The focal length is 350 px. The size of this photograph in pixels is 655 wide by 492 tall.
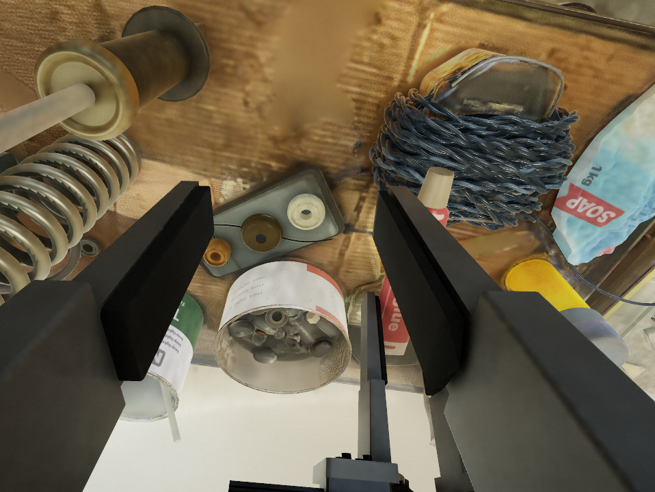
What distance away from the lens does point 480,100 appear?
254mm

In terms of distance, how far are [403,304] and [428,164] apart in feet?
0.692

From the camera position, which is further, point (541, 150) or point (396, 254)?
point (541, 150)

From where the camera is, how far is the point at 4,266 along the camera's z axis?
0.570 ft

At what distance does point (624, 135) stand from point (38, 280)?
0.401 meters

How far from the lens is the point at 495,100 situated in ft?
0.837

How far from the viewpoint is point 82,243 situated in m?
0.365

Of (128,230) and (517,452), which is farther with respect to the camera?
(128,230)

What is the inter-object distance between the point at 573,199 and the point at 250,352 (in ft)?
1.239

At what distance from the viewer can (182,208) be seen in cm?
6.7

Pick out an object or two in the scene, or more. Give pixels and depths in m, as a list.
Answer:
- brown flanged cylinder (137,76): 0.156 m
- blue twisted cord (506,167): 0.252 m
- light blue soap packet (629,146): 0.308 m

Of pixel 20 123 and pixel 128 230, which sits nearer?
pixel 128 230

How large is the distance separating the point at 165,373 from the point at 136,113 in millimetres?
281

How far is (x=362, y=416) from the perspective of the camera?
6.44 inches

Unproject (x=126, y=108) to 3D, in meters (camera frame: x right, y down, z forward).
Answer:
(-0.088, -0.060, 0.144)

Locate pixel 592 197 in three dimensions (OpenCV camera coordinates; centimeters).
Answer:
(23.0, -4.4, 33.1)

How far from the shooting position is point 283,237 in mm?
365

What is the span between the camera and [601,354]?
35mm
